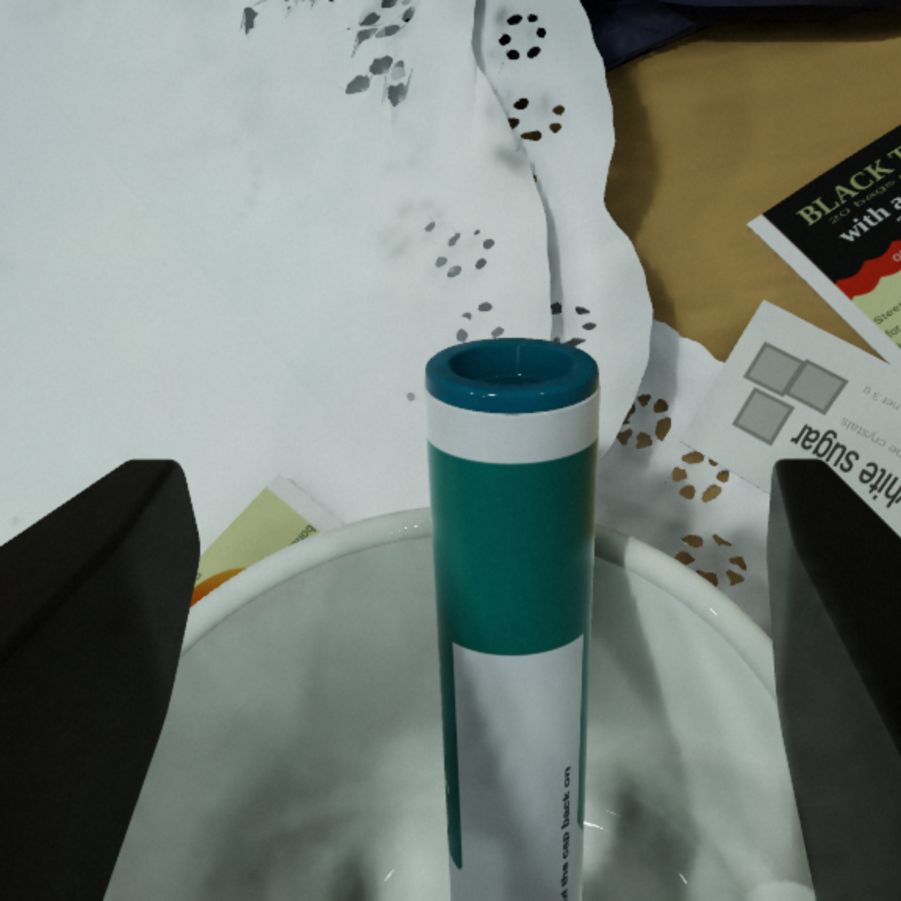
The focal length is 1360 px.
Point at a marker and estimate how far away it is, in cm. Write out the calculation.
Pixel: (491, 629)
Endpoints: (436, 619), (591, 619)
Span in the image = 591 - 436 = 155 px
Actual span ≈ 1.8 cm
Depth = focal length × actual span / span in the image = 1360 × 1.8 / 155 = 15.8 cm
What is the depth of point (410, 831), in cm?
23.0
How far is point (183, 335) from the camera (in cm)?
28.9
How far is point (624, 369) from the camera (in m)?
0.259
